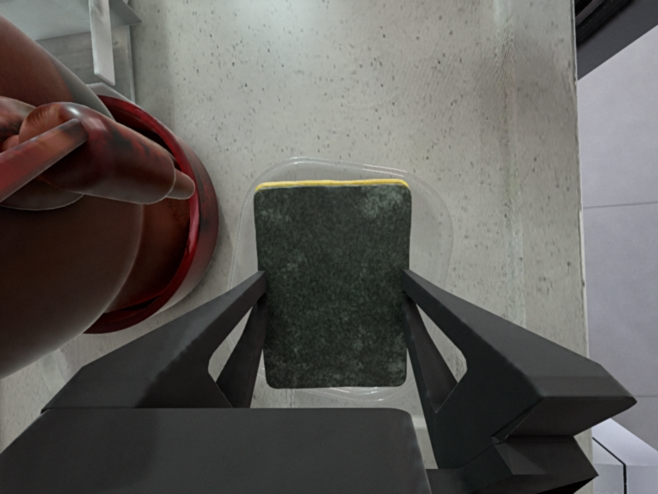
Assess if the point at (103, 317) is at a larger distance from the camera than the point at (614, 283). (yes/no)

no

Depth of the point at (373, 194) from the viewer? Roughly is fine.

10 cm

Distance of the point at (572, 63) from the lens? Roughly is fine.

16 cm

Where along the depth axis is the point at (24, 211), counting from the camera? Roughly is fine.

7 cm

Camera-to-point at (349, 146) range? Roughly is fine.

18 cm

